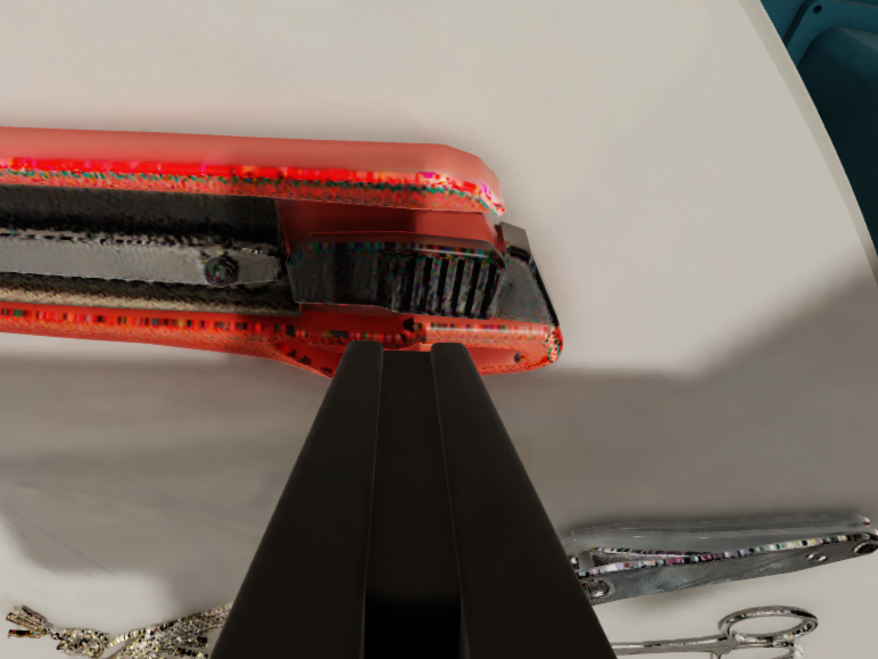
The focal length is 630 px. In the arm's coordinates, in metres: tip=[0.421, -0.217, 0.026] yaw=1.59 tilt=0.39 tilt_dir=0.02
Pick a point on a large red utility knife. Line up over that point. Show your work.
Large red utility knife: at (51, 242)
Going straight down, the gripper lands at: (405, 295)
Offset right in the image ≈ -0.055 m
Offset up in the image ≈ 0.005 m
Image right, in the arm's axes = (cos(yaw), sin(yaw)) = (cos(1.59), sin(1.59)) = (-0.019, 1.000)
Image up, in the arm's axes = (-sin(yaw), cos(yaw)) = (-1.000, -0.019)
Move = offset right · image right + offset up · image up = -0.055 · (-0.019, 1.000) + 0.005 · (-1.000, -0.019) = (-0.004, -0.055) m
Target = tip + move = (0.421, -0.217) + (-0.004, -0.055) = (0.417, -0.272) m
Length of the move = √((-0.004)² + (-0.055)²) = 0.055 m
Lined up to begin with (within 0.02 m)? 0.055 ≥ 0.02, so no
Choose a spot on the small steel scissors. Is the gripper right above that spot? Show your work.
Small steel scissors: at (720, 643)
Going straight down, the gripper lands at: (405, 295)
Offset right in the image ≈ 0.107 m
Offset up in the image ≈ -0.148 m
Image right, in the arm's axes = (cos(yaw), sin(yaw)) = (cos(1.59), sin(1.59)) = (-0.019, 1.000)
Image up, in the arm's axes = (-sin(yaw), cos(yaw)) = (-1.000, -0.019)
Move = offset right · image right + offset up · image up = 0.107 · (-0.019, 1.000) + (-0.148) · (-1.000, -0.019) = (0.146, 0.110) m
Target = tip + move = (0.421, -0.217) + (0.146, 0.110) = (0.567, -0.107) m
Length of the move = √(0.146² + 0.110²) = 0.183 m
Lined up (within 0.02 m)? 0.183 ≥ 0.02, so no
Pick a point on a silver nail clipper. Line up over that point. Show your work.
Silver nail clipper: at (655, 557)
Going straight down, the gripper lands at: (405, 295)
Offset right in the image ≈ 0.068 m
Offset up in the image ≈ -0.090 m
Image right, in the arm's axes = (cos(yaw), sin(yaw)) = (cos(1.59), sin(1.59)) = (-0.019, 1.000)
Image up, in the arm's axes = (-sin(yaw), cos(yaw)) = (-1.000, -0.019)
Move = offset right · image right + offset up · image up = 0.068 · (-0.019, 1.000) + (-0.090) · (-1.000, -0.019) = (0.089, 0.070) m
Target = tip + move = (0.421, -0.217) + (0.089, 0.070) = (0.510, -0.147) m
Length of the move = √(0.089² + 0.070²) = 0.113 m
Lined up to begin with (within 0.02 m)? 0.113 ≥ 0.02, so no
